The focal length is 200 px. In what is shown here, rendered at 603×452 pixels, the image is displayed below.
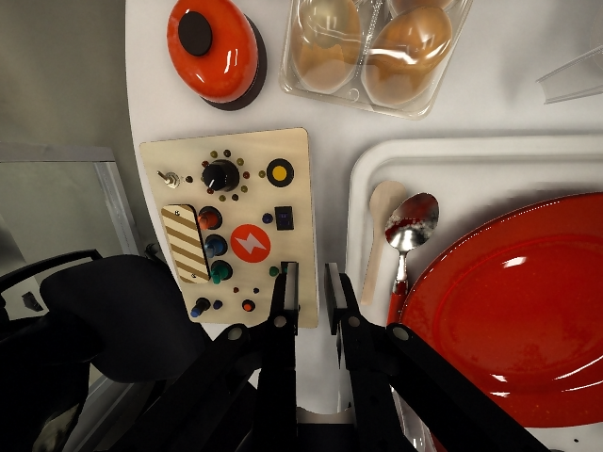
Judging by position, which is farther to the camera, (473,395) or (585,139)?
(585,139)

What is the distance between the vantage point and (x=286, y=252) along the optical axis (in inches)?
7.45

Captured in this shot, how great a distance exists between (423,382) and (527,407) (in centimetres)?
27.9

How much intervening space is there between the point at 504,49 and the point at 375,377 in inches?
9.07

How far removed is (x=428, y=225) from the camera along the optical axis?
17.8 cm

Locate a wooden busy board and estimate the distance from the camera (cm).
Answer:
[237,233], 18.9 cm

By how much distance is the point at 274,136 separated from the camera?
158 mm

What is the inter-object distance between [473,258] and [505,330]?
0.343ft

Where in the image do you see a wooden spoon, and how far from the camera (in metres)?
[381,214], 0.187 metres

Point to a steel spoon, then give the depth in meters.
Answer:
(424, 207), 0.166 meters

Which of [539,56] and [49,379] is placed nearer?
[539,56]

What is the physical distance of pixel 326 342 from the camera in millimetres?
254

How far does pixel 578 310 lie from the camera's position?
0.622 feet

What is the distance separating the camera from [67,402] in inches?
25.02

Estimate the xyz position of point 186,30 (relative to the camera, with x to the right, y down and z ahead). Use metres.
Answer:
(-0.074, -0.126, 0.130)

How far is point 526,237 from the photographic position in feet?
0.540

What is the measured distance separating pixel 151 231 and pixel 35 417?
2.454ft

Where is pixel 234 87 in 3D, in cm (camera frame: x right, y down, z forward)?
(-5.1, -10.4, 15.1)

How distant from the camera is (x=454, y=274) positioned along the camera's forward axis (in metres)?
0.181

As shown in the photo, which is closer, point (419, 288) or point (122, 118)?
point (419, 288)

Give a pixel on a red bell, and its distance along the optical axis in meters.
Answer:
(206, 28), 0.128 meters
